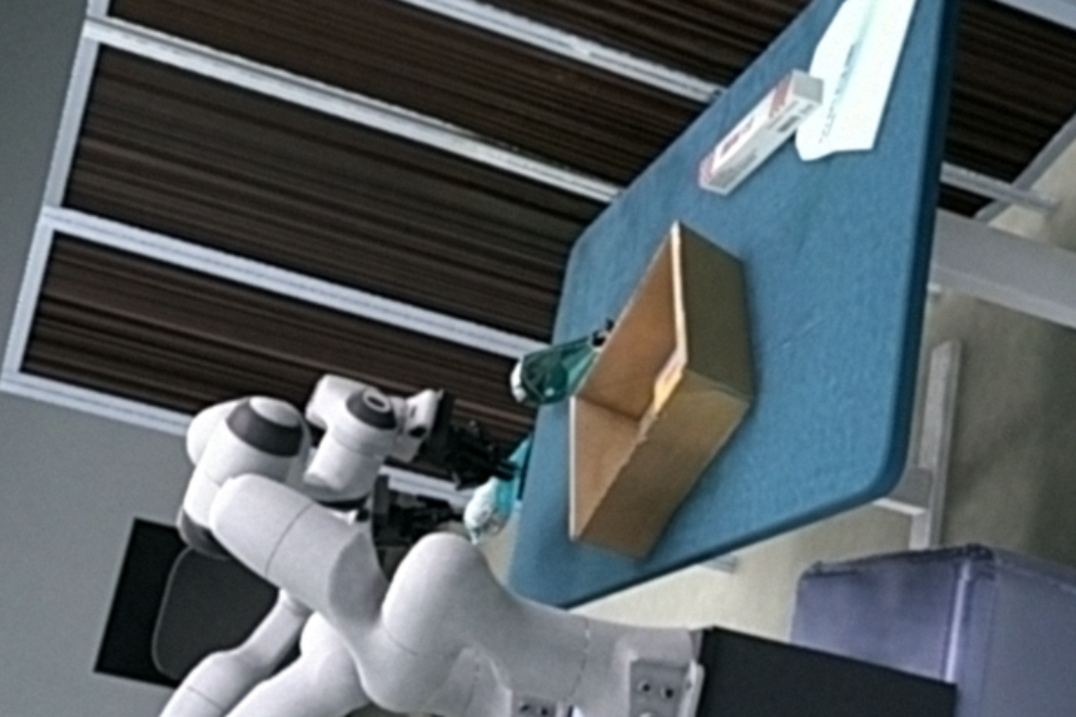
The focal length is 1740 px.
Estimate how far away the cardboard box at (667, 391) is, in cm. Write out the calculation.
True size ≈ 45.1 cm
Opposite edges: (580, 541), (743, 263)
Size in pixels = √((743 − 580)² + (541 − 263)²) = 322 px
Depth = focal length × true size / size in pixels = 1740 × 45.1 / 322 = 243.7 cm
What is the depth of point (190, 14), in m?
2.958
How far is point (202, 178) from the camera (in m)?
3.291
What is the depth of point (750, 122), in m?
2.403
